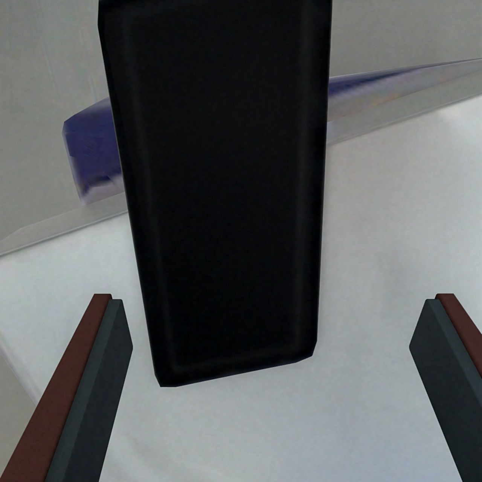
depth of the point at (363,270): 6 in
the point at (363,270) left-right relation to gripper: right
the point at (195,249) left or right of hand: left
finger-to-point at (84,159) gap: 5 in
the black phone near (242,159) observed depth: 5 in
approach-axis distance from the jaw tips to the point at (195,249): 1 in
